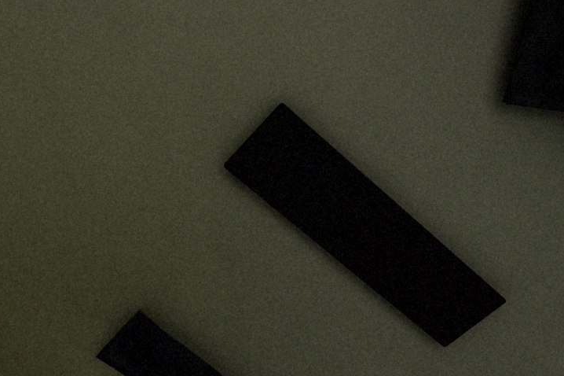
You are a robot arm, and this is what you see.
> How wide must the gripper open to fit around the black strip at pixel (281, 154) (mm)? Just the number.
15
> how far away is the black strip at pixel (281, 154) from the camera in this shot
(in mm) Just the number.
99
